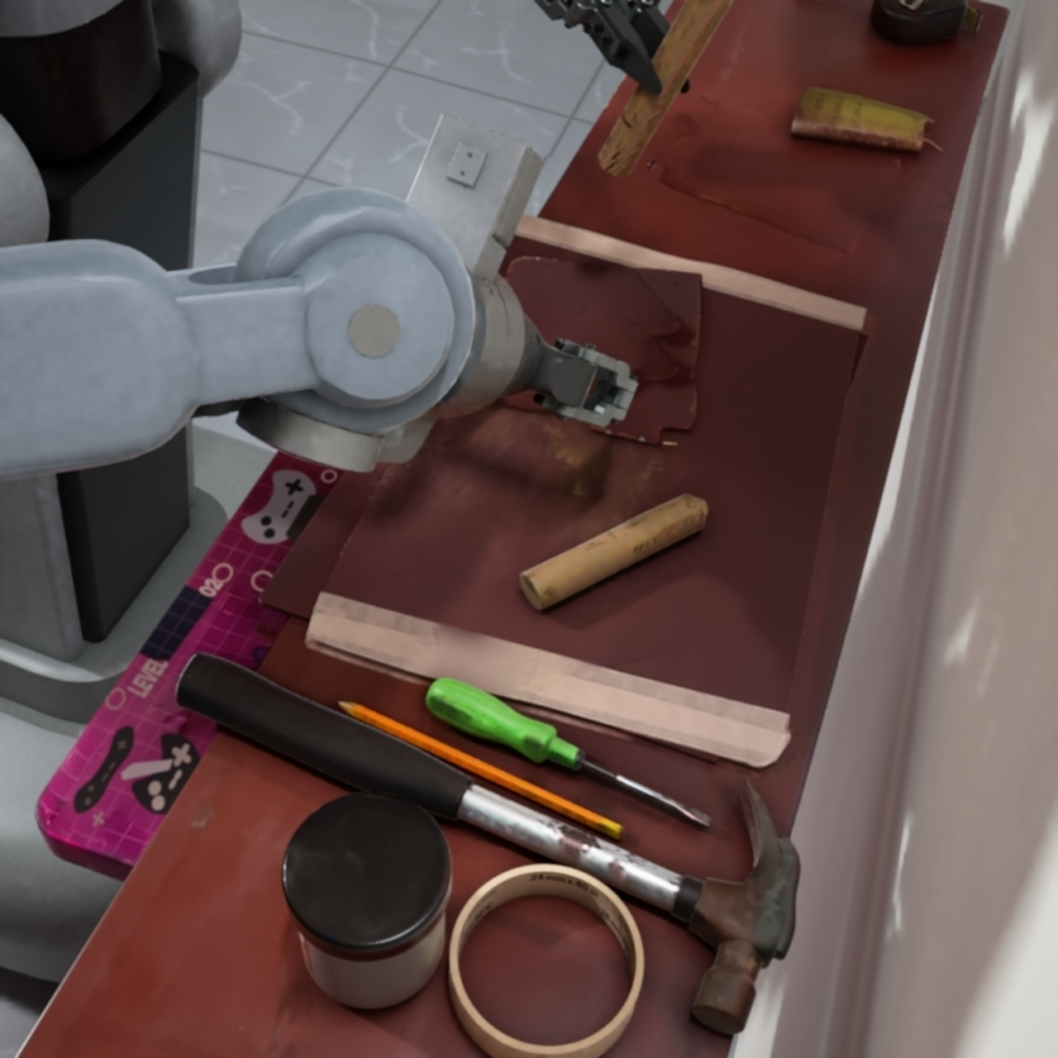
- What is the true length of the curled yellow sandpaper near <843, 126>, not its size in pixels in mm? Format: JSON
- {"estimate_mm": 103}
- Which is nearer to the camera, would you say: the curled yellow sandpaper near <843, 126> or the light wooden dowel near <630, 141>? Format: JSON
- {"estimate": "light wooden dowel"}
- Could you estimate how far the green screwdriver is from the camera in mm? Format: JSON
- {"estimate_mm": 686}
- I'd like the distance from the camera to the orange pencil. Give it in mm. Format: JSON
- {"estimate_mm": 664}
